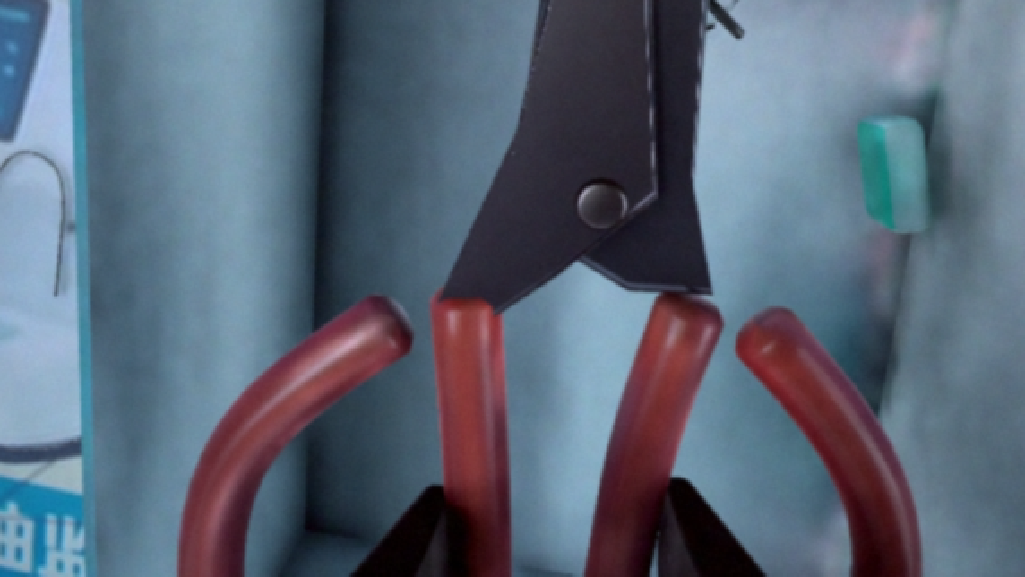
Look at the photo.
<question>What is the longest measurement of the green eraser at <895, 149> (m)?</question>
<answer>about 0.027 m</answer>
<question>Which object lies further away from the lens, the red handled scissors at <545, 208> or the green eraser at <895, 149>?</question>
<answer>the green eraser</answer>
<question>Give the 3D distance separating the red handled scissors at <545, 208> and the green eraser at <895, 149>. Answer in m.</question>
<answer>about 0.121 m</answer>
